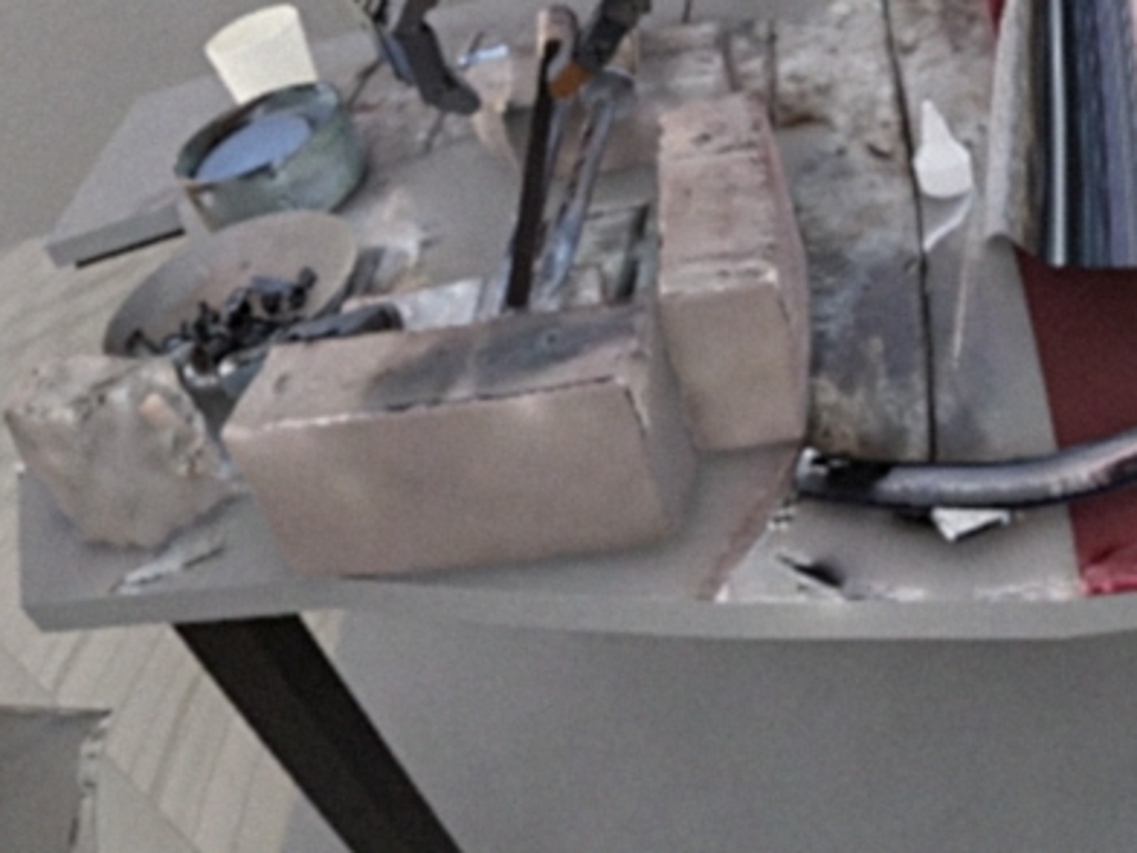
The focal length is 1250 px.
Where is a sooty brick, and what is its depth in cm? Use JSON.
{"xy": [587, 459], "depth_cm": 61.2}
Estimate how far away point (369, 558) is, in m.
0.691
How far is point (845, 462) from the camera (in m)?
0.612
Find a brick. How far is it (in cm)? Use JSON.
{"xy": [720, 308], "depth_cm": 61.2}
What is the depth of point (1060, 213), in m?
0.595
